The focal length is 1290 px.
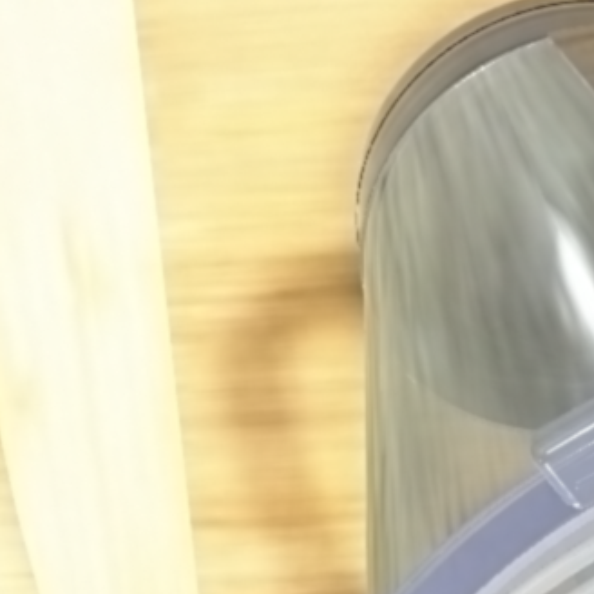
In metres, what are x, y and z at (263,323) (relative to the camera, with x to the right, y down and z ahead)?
(-0.007, 0.006, 0.280)

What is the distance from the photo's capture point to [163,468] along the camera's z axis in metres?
0.299

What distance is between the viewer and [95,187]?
0.264m

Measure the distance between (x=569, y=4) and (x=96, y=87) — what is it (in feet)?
0.310

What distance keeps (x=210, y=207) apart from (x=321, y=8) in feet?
0.156

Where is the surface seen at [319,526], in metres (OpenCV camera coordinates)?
(0.005, 0.055, 0.309)

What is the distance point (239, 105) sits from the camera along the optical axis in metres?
0.255

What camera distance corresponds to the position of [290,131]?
258 millimetres

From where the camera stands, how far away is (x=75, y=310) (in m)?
0.278

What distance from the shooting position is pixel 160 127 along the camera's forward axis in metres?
0.257

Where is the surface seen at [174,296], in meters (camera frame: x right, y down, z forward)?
(-0.026, 0.000, 0.276)

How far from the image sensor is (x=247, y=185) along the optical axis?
0.866ft

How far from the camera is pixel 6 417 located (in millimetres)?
292

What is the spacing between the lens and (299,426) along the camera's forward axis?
11.57 inches
